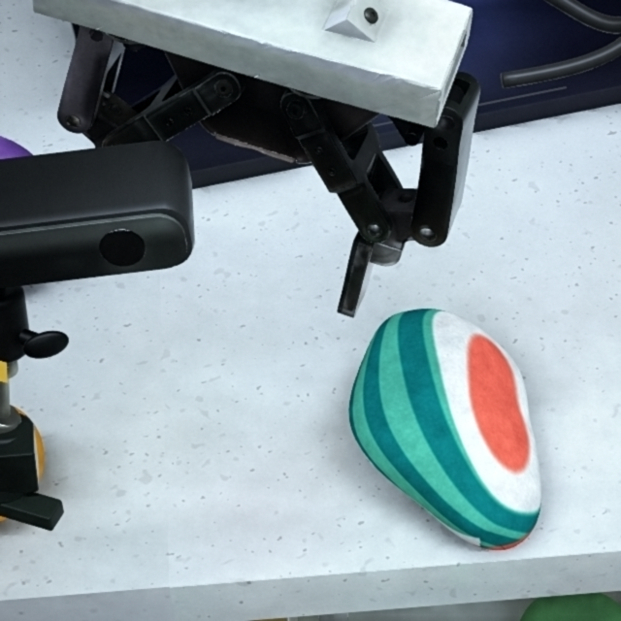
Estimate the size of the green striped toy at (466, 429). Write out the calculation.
Physical size: about 9.8 cm
Edge pixels: (366, 348), (541, 491)
Size in the image = sqrt((541 - 366)^2 + (491 - 348)^2) = 226 px
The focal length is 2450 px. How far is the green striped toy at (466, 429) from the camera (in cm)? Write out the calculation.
Depth = focal length * physical size / size in the image = 2450 * 9.8 / 226 = 106.2 cm
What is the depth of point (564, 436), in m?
1.086
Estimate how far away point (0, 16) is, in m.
1.336
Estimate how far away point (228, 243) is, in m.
1.192
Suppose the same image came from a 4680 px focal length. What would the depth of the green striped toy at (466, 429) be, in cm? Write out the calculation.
Depth = focal length * physical size / size in the image = 4680 * 9.8 / 226 = 202.9 cm
